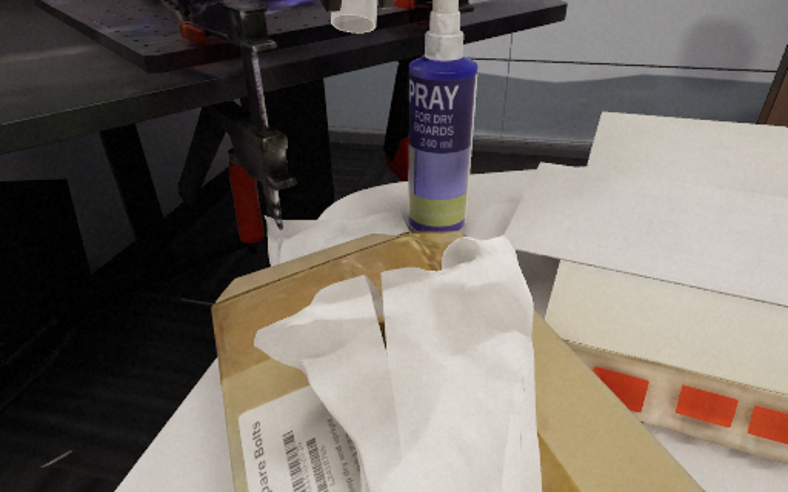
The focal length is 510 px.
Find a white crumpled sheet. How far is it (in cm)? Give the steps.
Location: (444, 377)
Edges: (303, 373), (534, 362)
Size in the image = √((534 − 303)² + (373 − 362)²) = 231 px
Physical size ≈ 7.5 cm
Depth = focal length × physical size ÷ size in the image = 510 × 7.5 ÷ 231 = 16.6 cm
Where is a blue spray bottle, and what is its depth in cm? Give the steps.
Location: (442, 137)
Edges: (409, 143), (472, 144)
Size in the image = √((472 − 409)² + (144 − 143)²) = 63 px
Physical size ≈ 4.9 cm
Depth = focal length × physical size ÷ size in the image = 510 × 4.9 ÷ 63 = 39.7 cm
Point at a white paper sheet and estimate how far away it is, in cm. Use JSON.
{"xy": [741, 251], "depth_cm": 33.0}
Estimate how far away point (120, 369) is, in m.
1.281
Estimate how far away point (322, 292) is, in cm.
15.5
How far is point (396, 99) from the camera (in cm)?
56.9
